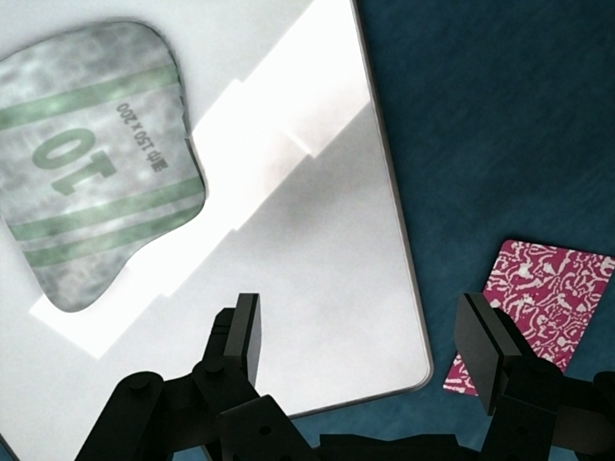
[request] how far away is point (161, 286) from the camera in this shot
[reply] about 225 millimeters
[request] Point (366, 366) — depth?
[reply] about 244 millimeters
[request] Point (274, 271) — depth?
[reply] about 222 millimeters
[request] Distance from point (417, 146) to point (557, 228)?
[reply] about 75 millimeters
